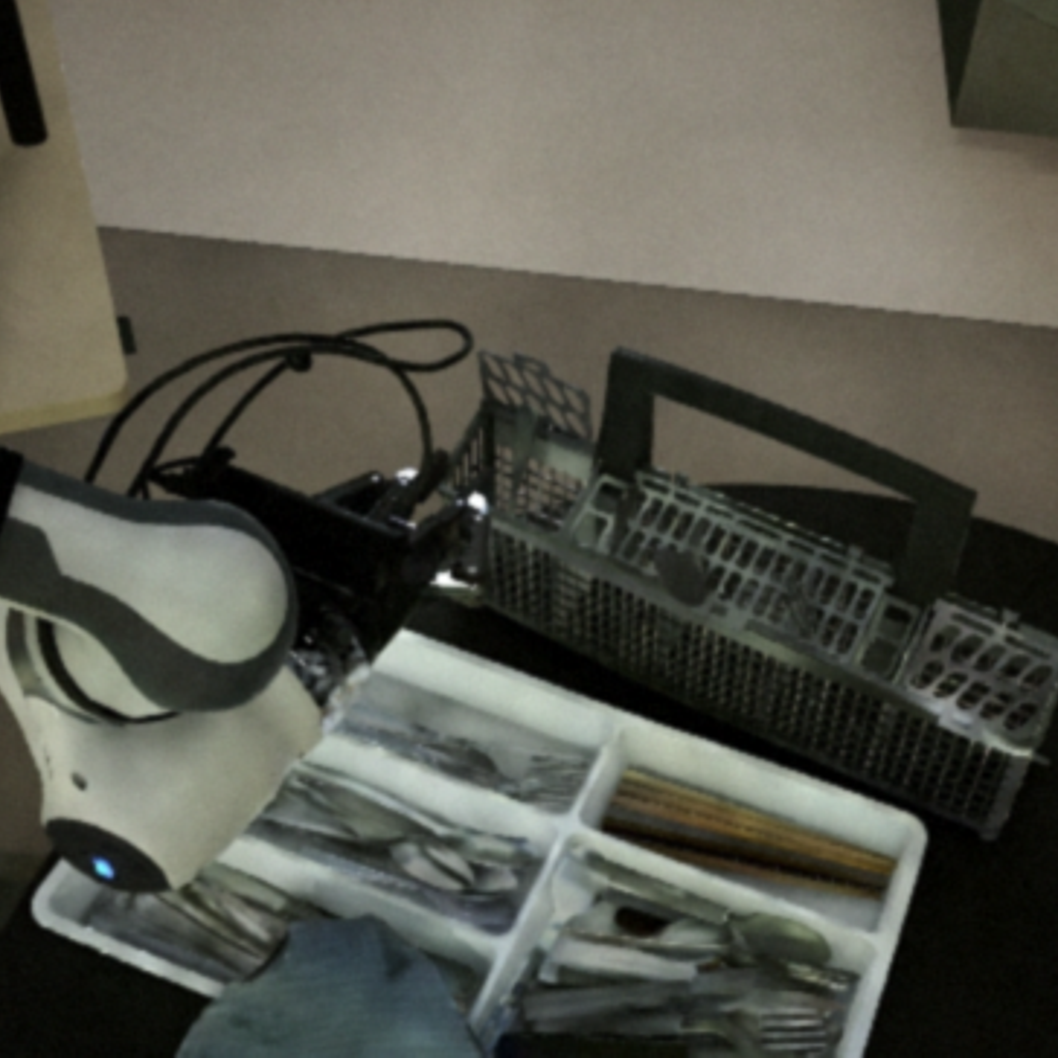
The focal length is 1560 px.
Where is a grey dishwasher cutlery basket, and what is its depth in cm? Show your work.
Location: (585, 460)
Endpoints: (465, 432), (1057, 699)
Apparent size = sqrt((1057 - 465)^2 + (699 - 432)^2) = 649 px
Real size: about 46.4 cm
Distance from the camera = focal length * real size / apparent size = 1560 * 46.4 / 649 = 111.5 cm
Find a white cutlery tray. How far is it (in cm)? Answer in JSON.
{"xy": [547, 719], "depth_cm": 110.6}
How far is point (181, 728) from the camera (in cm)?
80.5
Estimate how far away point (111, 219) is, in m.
2.617
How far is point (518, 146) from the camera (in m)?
2.866
